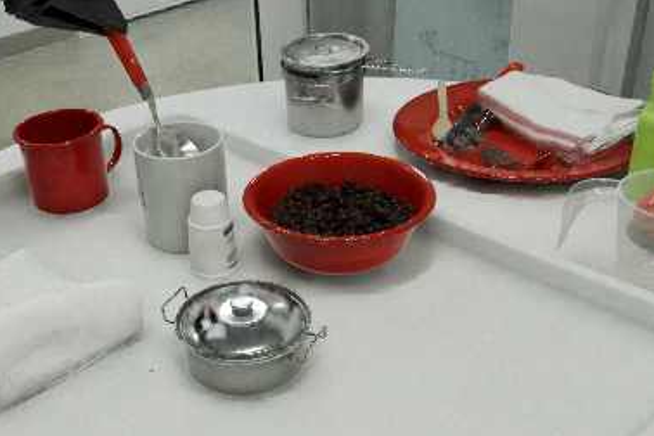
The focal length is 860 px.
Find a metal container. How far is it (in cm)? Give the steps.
Pixel: (338, 99)
Edge pixels: (285, 104), (363, 102)
Size in pixels = sqrt((363 - 285)^2 + (104 - 102)^2) = 78 px
Real size ≈ 8.7 cm
Depth = focal length * real size / size in pixels = 860 * 8.7 / 78 = 95.9 cm
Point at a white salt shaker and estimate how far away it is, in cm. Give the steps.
Pixel: (215, 234)
Edge pixels: (211, 190), (215, 279)
Size in pixels = sqrt((215 - 211)^2 + (279 - 190)^2) = 89 px
Real size ≈ 7.7 cm
Depth = focal length * real size / size in pixels = 860 * 7.7 / 89 = 74.4 cm
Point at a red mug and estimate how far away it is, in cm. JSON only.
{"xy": [78, 160], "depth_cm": 83.0}
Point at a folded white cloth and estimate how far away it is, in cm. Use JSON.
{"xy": [594, 128], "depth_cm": 85.5}
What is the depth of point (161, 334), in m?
0.68
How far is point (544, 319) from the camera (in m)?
0.65
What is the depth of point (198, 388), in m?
0.62
